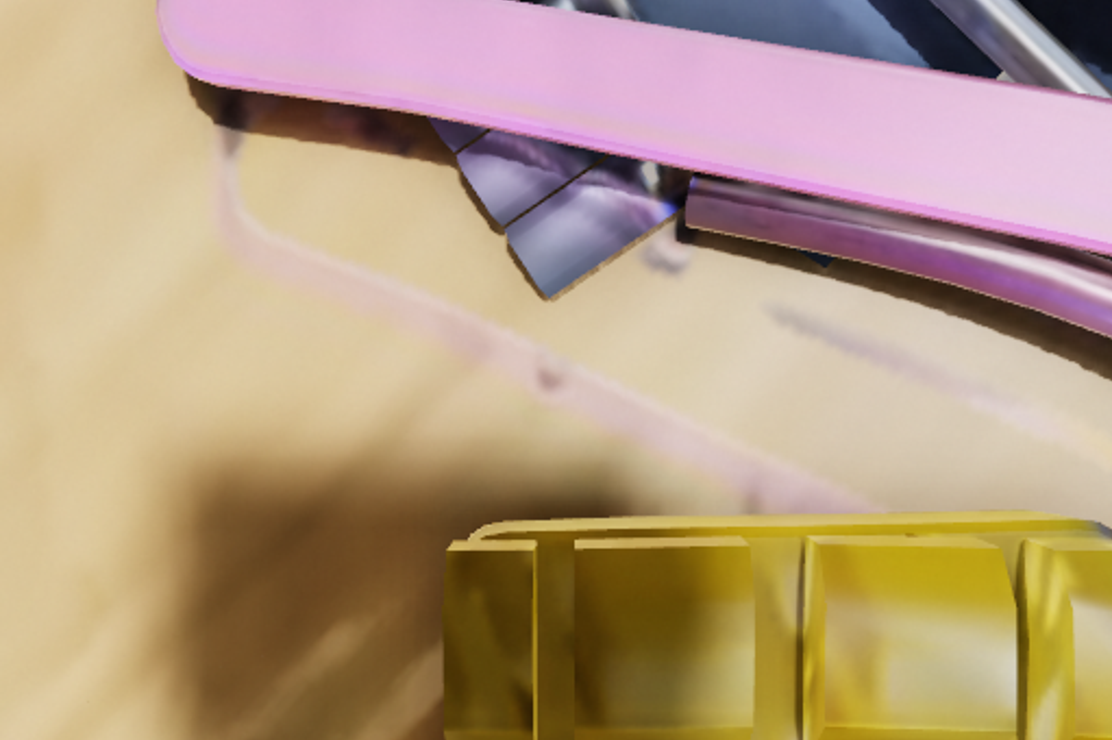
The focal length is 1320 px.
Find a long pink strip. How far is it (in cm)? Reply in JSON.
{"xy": [1054, 181], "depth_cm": 10.4}
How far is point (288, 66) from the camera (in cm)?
10.9
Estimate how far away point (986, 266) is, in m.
0.110
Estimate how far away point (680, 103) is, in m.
0.106
